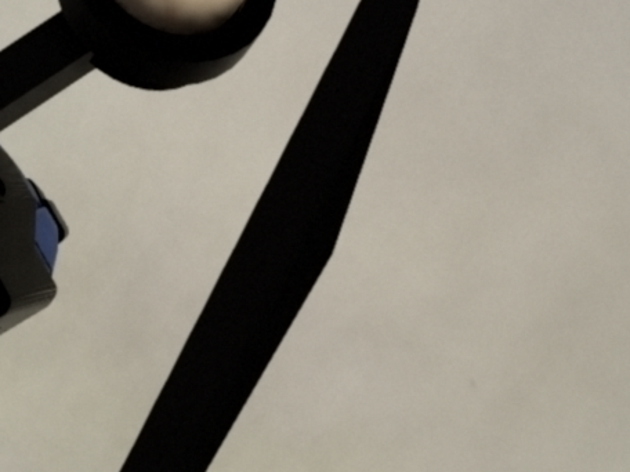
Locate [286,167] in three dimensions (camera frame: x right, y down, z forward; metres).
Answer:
(-0.004, -0.009, 0.145)

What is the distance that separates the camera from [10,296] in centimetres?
20.5

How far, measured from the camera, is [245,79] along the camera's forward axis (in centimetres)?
37.7

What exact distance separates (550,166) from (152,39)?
0.733 feet

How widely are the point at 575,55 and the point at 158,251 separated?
0.159 meters

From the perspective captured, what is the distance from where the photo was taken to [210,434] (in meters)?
0.149

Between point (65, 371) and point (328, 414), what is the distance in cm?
8.8

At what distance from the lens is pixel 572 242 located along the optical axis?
38.8cm

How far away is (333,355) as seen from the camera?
37.2cm

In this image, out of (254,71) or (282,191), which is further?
(254,71)

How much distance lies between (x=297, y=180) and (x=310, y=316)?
9.03 inches

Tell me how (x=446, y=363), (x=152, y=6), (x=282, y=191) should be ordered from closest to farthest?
(x=282, y=191), (x=152, y=6), (x=446, y=363)

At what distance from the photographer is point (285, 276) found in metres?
0.147

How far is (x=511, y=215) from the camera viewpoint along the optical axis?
1.265ft

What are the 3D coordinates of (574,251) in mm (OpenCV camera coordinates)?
(87, 5, 387)

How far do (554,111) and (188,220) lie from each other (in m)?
0.131

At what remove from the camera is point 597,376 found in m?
0.384

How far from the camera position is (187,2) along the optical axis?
188mm

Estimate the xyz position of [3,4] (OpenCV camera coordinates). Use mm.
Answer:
(-106, -79, 368)

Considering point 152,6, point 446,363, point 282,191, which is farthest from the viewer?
point 446,363

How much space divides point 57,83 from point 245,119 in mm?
170

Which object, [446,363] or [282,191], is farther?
[446,363]
